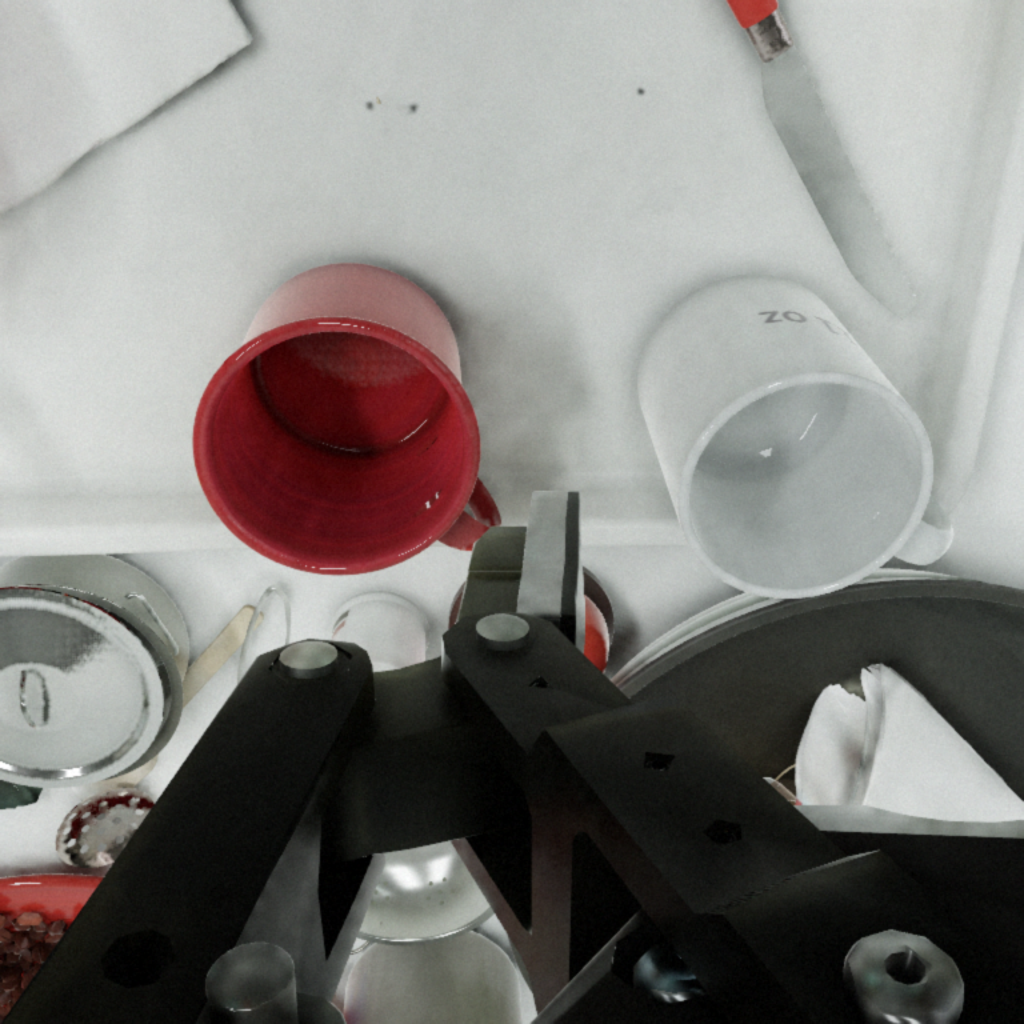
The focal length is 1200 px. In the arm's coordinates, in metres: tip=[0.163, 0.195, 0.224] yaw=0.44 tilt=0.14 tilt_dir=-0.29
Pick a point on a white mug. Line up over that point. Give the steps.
White mug: pixel (747, 372)
Going straight down, the gripper lands at: (592, 125)
Error right in the picture ~ 0.041 m
Error up in the picture ~ -0.059 m
Picture right, in the arm's axes = (cos(yaw), sin(yaw)) = (cos(0.44), sin(0.44)) = (0.905, 0.426)
Picture up, in the arm's axes = (-sin(yaw), cos(yaw)) = (-0.426, 0.905)
Move = error right * picture right + error up * picture up = 0.041 * (0.905, 0.426) + (-0.059) * (-0.426, 0.905) = (0.062, -0.036) m
New position = tip + move = (0.163, 0.195) + (0.062, -0.036) = (0.225, 0.159) m
Length of the move = sqrt(0.062**2 + (-0.036)**2) = 0.072 m
Lined up to begin with (within 0.02 m)? 0.072 >= 0.02, so no
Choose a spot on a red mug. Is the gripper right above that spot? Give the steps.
Red mug: pixel (387, 454)
Going straight down, the gripper lands at: (592, 125)
Error right in the picture ~ -0.079 m
Error up in the picture ~ -0.122 m
Picture right, in the arm's axes = (cos(yaw), sin(yaw)) = (cos(0.44), sin(0.44)) = (0.905, 0.426)
Picture up, in the arm's axes = (-sin(yaw), cos(yaw)) = (-0.426, 0.905)
Move = error right * picture right + error up * picture up = -0.079 * (0.905, 0.426) + (-0.122) * (-0.426, 0.905) = (-0.020, -0.144) m
New position = tip + move = (0.163, 0.195) + (-0.020, -0.144) = (0.143, 0.051) m
Length of the move = sqrt((-0.020)**2 + (-0.144)**2) = 0.145 m
Lined up (within 0.02 m)? 0.145 >= 0.02, so no
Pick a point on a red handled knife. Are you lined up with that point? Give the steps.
Red handled knife: pixel (822, 151)
Going straight down, the gripper lands at: (592, 125)
Error right in the picture ~ 0.080 m
Error up in the picture ~ -0.010 m
Picture right, in the arm's axes = (cos(yaw), sin(yaw)) = (cos(0.44), sin(0.44)) = (0.905, 0.426)
Picture up, in the arm's axes = (-sin(yaw), cos(yaw)) = (-0.426, 0.905)
Move = error right * picture right + error up * picture up = 0.080 * (0.905, 0.426) + (-0.010) * (-0.426, 0.905) = (0.077, 0.025) m
New position = tip + move = (0.163, 0.195) + (0.077, 0.025) = (0.240, 0.220) m
Length of the move = sqrt(0.077**2 + 0.025**2) = 0.081 m
Lined up (within 0.02 m)? 0.081 >= 0.02, so no
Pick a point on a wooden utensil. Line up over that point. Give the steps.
Wooden utensil: pixel (203, 671)
Going straight down, the gripper lands at: (592, 125)
Error right in the picture ~ -0.166 m
Error up in the picture ~ -0.227 m
Picture right, in the arm's axes = (cos(yaw), sin(yaw)) = (cos(0.44), sin(0.44)) = (0.905, 0.426)
Picture up, in the arm's axes = (-sin(yaw), cos(yaw)) = (-0.426, 0.905)
Move = error right * picture right + error up * picture up = -0.166 * (0.905, 0.426) + (-0.227) * (-0.426, 0.905) = (-0.054, -0.276) m
New position = tip + move = (0.163, 0.195) + (-0.054, -0.276) = (0.109, -0.081) m
Length of the move = sqrt((-0.054)**2 + (-0.276)**2) = 0.281 m
Lined up to begin with (within 0.02 m)? 0.281 >= 0.02, so no
